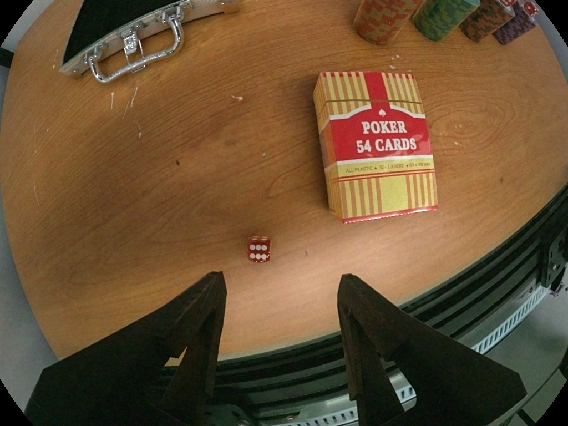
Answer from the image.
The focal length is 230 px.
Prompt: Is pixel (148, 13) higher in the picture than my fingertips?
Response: Yes.

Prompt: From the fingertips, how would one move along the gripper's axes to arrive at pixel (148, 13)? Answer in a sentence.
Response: Expressed in the hand's own frame, the displacement to pixel (148, 13) is 0.117 m to the left, 0.171 m up and 0.116 m forward.

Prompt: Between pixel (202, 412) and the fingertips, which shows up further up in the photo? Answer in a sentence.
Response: In the photo, the fingertips appear further up.

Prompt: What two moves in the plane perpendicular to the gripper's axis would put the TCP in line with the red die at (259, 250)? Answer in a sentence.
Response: In the gripper's frame, pointing the fingers straight at the red die at (259, 250) calls for a shift of 0.015 m to the left and 0.022 m down.

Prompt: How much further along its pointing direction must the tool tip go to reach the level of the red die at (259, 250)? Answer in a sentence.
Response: The fingertips would draw level with the red die at (259, 250) after a forward move of 0.054 m.

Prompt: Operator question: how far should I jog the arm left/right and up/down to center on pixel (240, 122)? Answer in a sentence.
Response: Lining up the fingers on pixel (240, 122) means moving them 0.032 m to the left and 0.057 m up.

